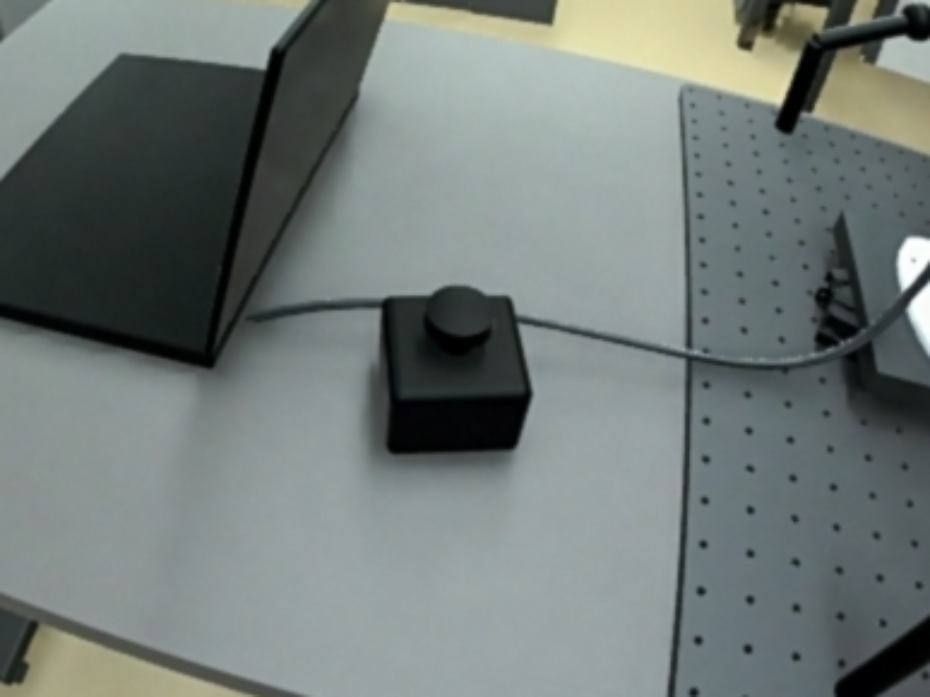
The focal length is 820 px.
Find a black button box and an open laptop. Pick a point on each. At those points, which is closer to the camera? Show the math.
Black button box: pixel (452, 356), depth: about 45.8 cm
Open laptop: pixel (188, 198), depth: about 59.8 cm
Compare the depths: 45.8 < 59.8
Closer: black button box
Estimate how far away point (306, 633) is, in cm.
41.2
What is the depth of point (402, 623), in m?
0.418
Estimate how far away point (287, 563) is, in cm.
43.7
